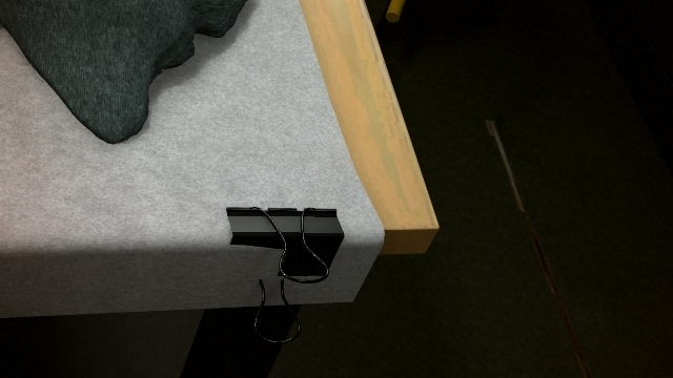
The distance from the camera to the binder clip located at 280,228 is 2.3 feet.
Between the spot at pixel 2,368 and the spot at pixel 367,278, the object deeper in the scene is the spot at pixel 367,278.
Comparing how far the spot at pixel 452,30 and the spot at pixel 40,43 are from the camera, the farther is the spot at pixel 452,30.
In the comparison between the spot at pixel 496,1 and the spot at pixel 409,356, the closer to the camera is the spot at pixel 409,356.
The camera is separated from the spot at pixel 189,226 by 2.2 feet.
